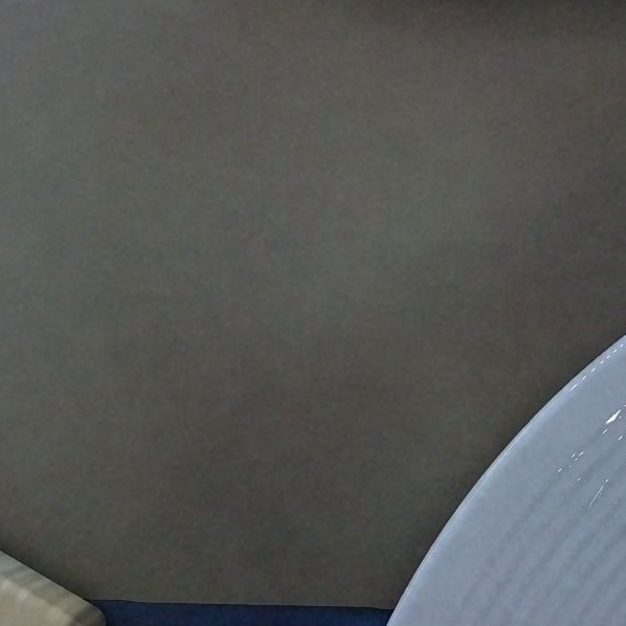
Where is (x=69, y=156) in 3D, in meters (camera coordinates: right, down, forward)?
(-0.041, -0.026, 0.180)

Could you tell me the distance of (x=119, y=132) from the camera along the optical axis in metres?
0.181

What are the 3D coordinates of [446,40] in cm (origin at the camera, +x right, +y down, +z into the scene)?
(2.2, -4.6, 18.4)

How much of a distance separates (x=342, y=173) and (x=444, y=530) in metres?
0.069

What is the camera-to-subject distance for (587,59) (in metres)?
0.184

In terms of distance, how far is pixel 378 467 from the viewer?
0.173 meters

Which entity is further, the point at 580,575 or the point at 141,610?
the point at 141,610

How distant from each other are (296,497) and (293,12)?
0.082 meters

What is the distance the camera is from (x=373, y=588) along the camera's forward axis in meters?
0.170

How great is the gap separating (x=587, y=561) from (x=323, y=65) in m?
0.093

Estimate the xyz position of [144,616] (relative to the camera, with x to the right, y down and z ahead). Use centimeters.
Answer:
(-2.7, 4.9, 16.9)

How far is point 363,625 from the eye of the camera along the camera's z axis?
0.555ft

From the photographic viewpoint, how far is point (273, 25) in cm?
18.4

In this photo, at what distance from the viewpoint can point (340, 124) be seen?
18.1 centimetres

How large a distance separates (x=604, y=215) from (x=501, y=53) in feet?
0.106

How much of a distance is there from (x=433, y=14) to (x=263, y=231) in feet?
0.154

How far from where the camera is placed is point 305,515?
172 millimetres

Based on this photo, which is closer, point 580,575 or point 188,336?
point 580,575

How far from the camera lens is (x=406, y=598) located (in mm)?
133

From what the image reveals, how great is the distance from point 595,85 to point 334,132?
44 millimetres
